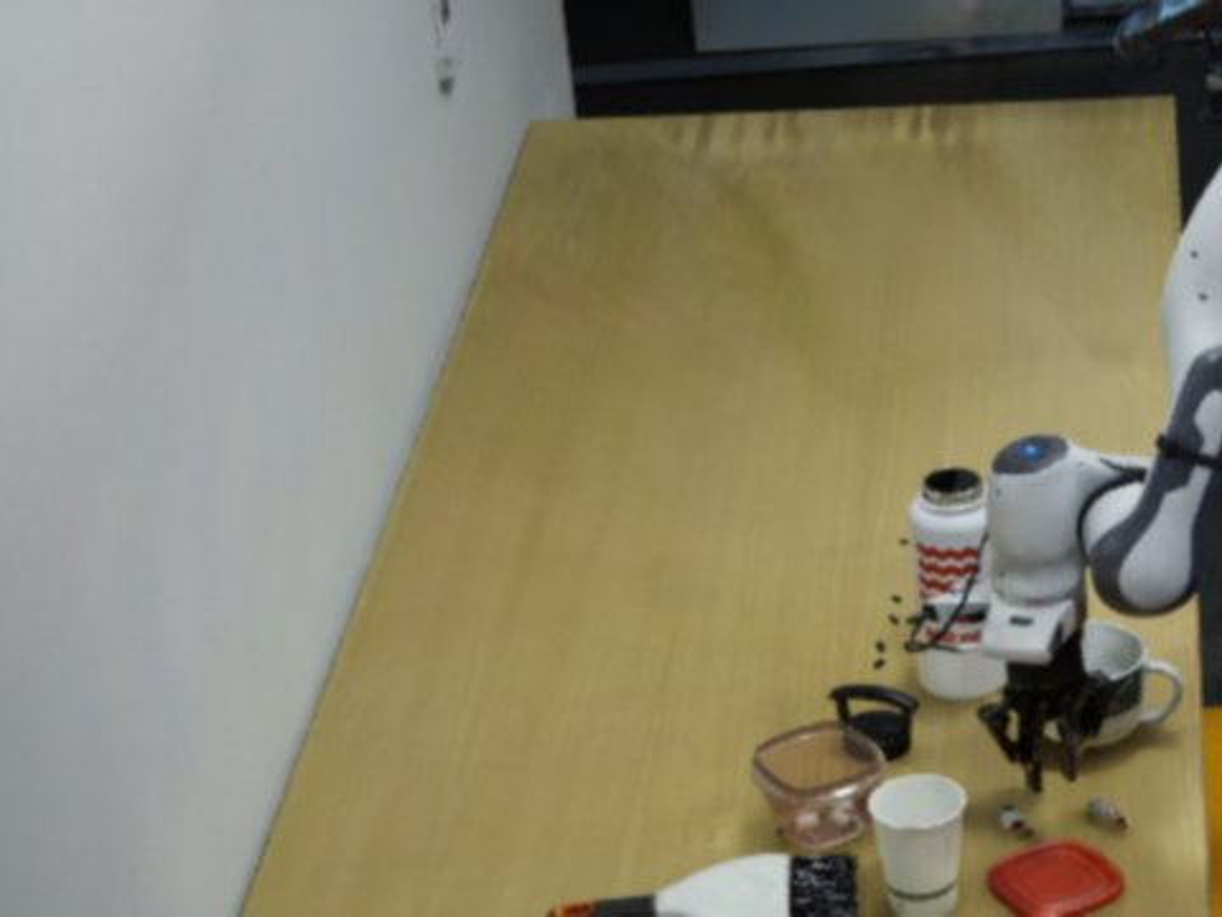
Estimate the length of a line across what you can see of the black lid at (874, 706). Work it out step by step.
Actual size: about 7.9 cm
Edges: (851, 685), (911, 738)
Apparent size = sqrt((911 - 851)^2 + (738 - 685)^2) = 80 px
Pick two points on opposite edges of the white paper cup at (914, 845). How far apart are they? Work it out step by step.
Actual size: about 7.3 cm
Edges: (878, 845), (959, 845)
Apparent size = 959 - 878 = 81 px
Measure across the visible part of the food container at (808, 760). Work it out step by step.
Actual size: about 12.4 cm
Edges: (768, 809), (883, 752)
Apparent size = sqrt((883 - 768)^2 + (809 - 752)^2) = 128 px
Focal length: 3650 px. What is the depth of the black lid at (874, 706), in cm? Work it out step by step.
Distance = focal length * actual size / apparent size = 3650 * 7.9 / 80 = 360.4 cm
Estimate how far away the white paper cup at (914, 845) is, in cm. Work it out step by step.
Distance = focal length * actual size / apparent size = 3650 * 7.3 / 81 = 329.0 cm
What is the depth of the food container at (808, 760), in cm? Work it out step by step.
Distance = focal length * actual size / apparent size = 3650 * 12.4 / 128 = 353.6 cm
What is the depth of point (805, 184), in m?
4.900
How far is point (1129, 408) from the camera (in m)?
4.237
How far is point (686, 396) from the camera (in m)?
4.349
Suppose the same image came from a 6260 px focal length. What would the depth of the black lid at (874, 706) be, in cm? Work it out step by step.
Distance = focal length * actual size / apparent size = 6260 * 7.9 / 80 = 618.2 cm
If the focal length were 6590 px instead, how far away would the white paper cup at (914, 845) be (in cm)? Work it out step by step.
Distance = focal length * actual size / apparent size = 6590 * 7.3 / 81 = 593.9 cm
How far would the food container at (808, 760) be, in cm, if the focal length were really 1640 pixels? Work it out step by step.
Distance = focal length * actual size / apparent size = 1640 * 12.4 / 128 = 158.9 cm
